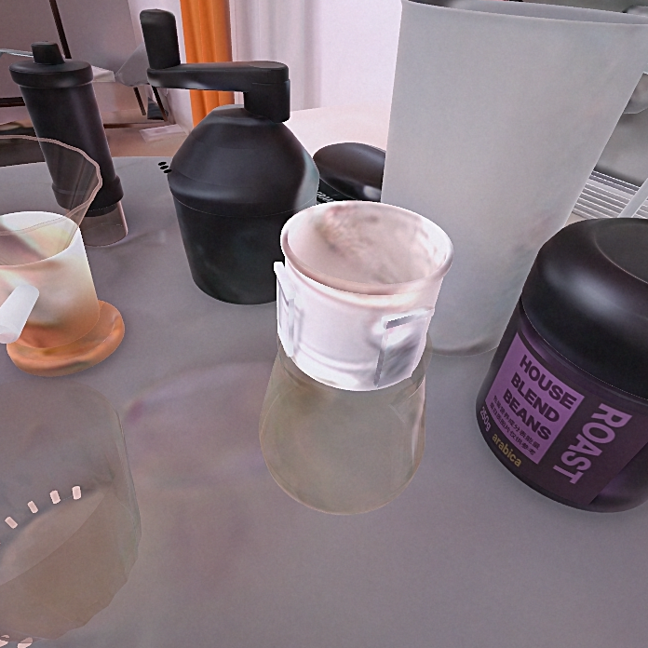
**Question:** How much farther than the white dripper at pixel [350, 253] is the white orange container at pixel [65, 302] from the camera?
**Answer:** 6.8 centimetres

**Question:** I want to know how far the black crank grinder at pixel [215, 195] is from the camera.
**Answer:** 28.3 centimetres

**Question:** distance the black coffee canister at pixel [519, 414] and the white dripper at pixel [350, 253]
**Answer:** 12.3 centimetres

